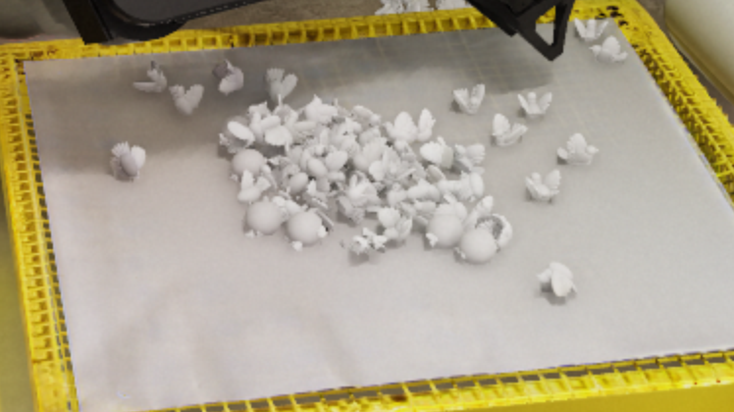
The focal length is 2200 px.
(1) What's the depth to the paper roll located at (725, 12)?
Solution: 1.98 m
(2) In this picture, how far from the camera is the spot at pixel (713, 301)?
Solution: 1.65 m
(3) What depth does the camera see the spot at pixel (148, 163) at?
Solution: 1.81 m
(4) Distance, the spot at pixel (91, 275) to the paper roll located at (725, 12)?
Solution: 0.66 m
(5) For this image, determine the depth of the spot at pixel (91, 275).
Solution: 1.65 m
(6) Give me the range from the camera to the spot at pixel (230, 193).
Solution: 1.78 m
